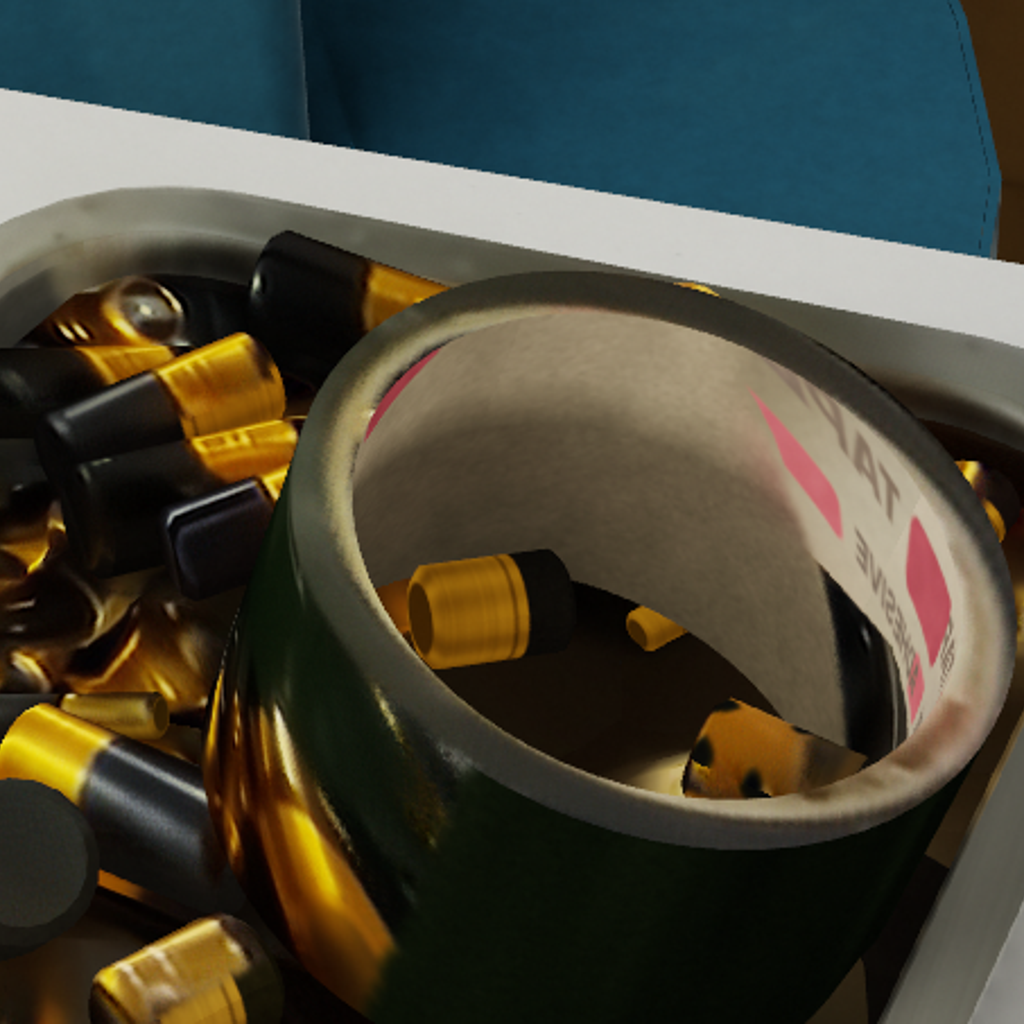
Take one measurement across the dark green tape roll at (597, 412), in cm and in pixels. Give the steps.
True size ≈ 8.9 cm
Edges: (257, 557), (951, 802)
Size in the image = √((951 − 257)² + (802 − 557)²) = 736 px
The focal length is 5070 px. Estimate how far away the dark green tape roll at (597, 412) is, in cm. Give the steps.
Distance = focal length × true size / size in the image = 5070 × 8.9 / 736 = 61.3 cm
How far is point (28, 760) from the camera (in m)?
0.660
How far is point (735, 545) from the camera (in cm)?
67.7
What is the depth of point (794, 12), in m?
1.511
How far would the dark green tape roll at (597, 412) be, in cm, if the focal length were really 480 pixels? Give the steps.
Distance = focal length × true size / size in the image = 480 × 8.9 / 736 = 5.8 cm
